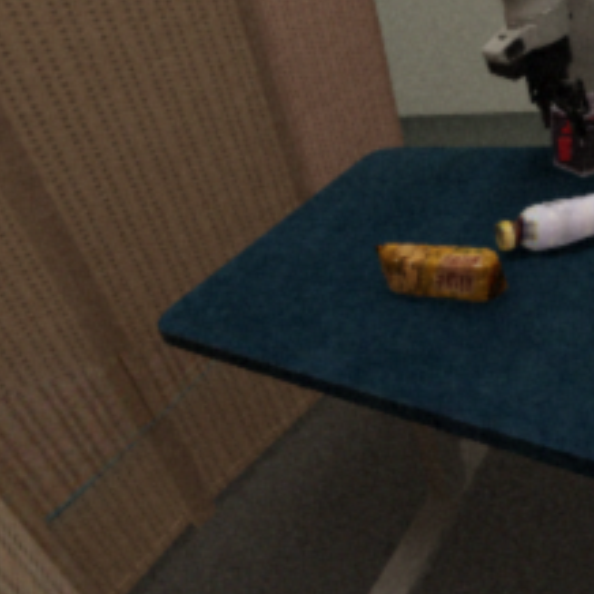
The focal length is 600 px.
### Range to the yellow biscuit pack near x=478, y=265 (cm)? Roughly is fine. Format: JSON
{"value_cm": 71}

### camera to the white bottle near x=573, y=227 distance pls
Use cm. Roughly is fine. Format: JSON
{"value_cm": 76}

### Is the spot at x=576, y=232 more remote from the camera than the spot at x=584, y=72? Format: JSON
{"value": false}

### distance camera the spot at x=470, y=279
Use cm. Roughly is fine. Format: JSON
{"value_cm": 73}

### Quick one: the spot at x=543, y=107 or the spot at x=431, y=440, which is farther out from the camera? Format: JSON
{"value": "spot at x=431, y=440"}

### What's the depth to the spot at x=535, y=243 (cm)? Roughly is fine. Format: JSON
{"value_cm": 78}

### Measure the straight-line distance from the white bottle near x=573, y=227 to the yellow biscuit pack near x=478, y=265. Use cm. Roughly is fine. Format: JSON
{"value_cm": 17}

